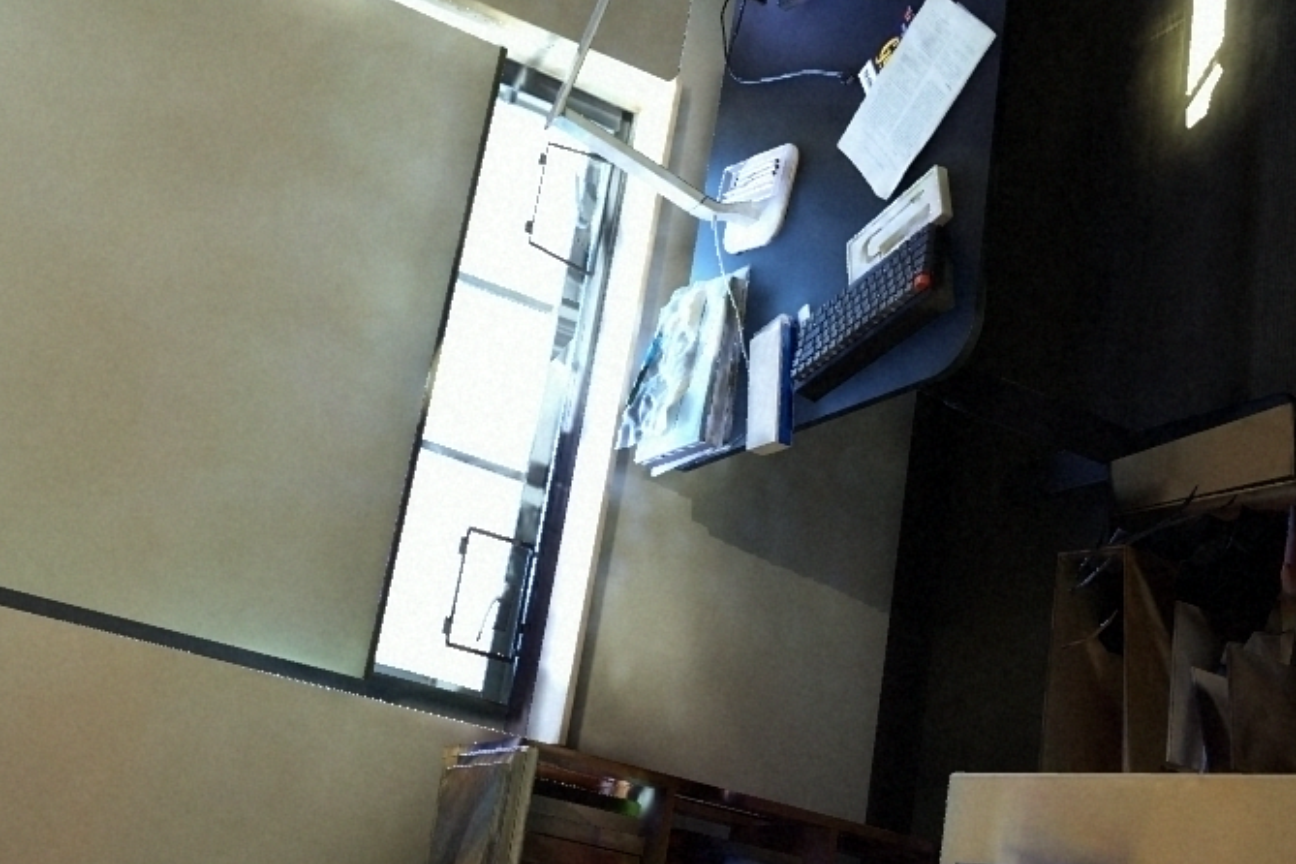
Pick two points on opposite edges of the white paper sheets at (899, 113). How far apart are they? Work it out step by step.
Real size ~ 28.1 cm
Edge pixels: (862, 172), (966, 9)
Size in pixels = sqrt((966 - 862)**2 + (172 - 9)**2) = 193 px
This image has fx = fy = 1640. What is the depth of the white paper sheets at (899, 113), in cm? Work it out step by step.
Depth = focal length * real size / size in pixels = 1640 * 28.1 / 193 = 238.8 cm
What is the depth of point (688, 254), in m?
3.119
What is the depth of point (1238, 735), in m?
2.047
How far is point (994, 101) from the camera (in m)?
2.268
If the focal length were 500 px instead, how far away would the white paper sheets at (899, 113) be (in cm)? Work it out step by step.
Depth = focal length * real size / size in pixels = 500 * 28.1 / 193 = 72.8 cm
